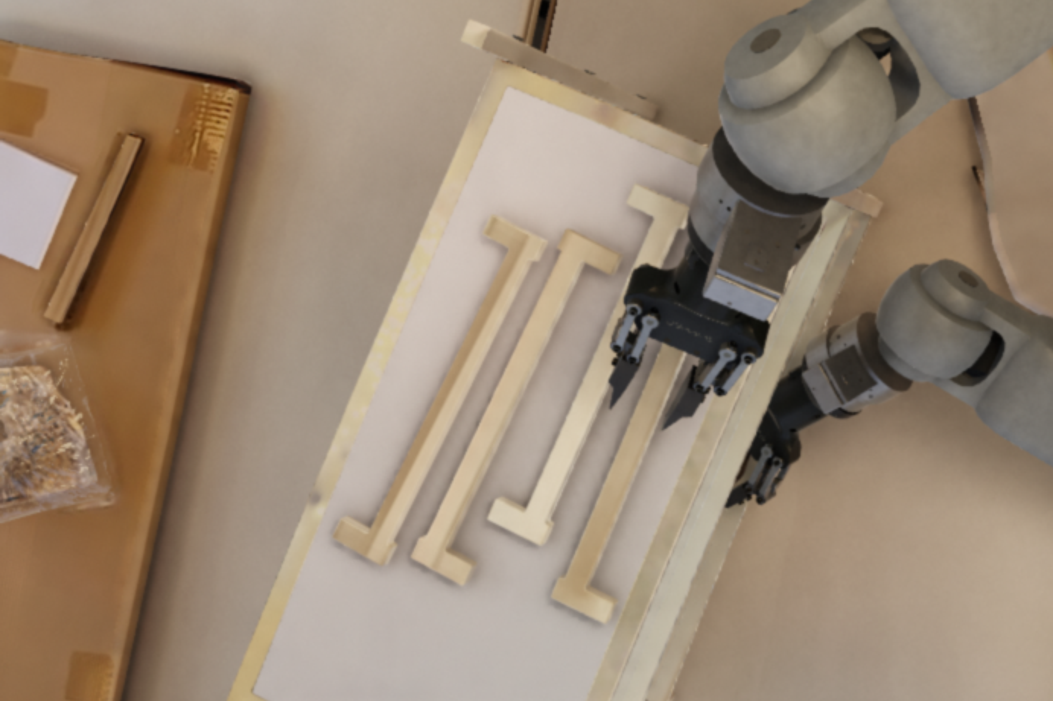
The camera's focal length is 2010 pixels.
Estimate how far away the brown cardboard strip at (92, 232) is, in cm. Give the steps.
Actual span ≈ 20.4 cm
Endpoints: (53, 319), (138, 134)
Span in pixels = √((138 - 53)² + (319 - 134)²) = 204 px
Depth = focal length · actual span / span in pixels = 2010 · 20.4 / 204 = 201.0 cm
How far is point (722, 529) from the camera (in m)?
1.877
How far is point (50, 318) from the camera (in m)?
2.020
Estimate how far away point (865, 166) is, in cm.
110.6
